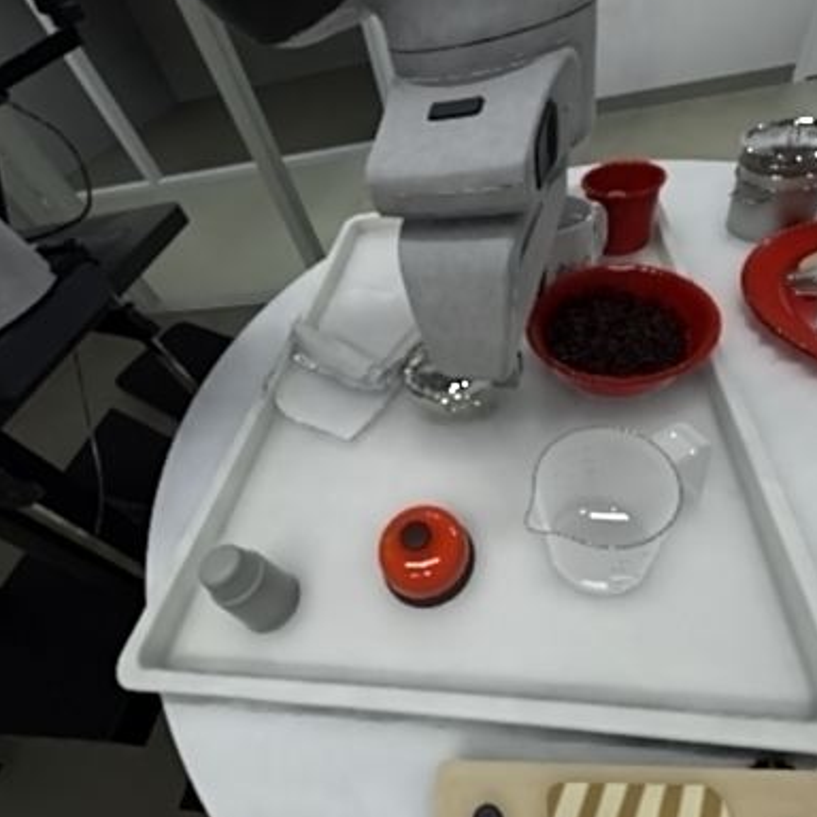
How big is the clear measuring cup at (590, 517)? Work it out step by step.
Real size ~ 10.4 cm
Endpoints: (555, 567), (646, 438)
Apparent size = sqrt((646 - 555)**2 + (567 - 438)**2) = 158 px
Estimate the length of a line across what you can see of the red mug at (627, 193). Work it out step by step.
Real size ~ 10.9 cm
Endpoints: (618, 161), (643, 248)
Apparent size = sqrt((643 - 618)**2 + (248 - 161)**2) = 91 px
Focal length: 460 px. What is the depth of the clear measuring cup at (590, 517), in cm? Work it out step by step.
Depth = focal length * real size / apparent size = 460 * 10.4 / 158 = 30.3 cm
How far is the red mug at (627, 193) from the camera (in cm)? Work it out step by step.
Depth = focal length * real size / apparent size = 460 * 10.9 / 91 = 55.1 cm
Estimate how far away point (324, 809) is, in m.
0.263
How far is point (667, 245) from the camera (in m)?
0.510
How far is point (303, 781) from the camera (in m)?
0.274
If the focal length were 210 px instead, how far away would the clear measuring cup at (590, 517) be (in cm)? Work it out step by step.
Depth = focal length * real size / apparent size = 210 * 10.4 / 158 = 13.8 cm
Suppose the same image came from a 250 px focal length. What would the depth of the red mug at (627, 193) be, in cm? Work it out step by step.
Depth = focal length * real size / apparent size = 250 * 10.9 / 91 = 29.9 cm
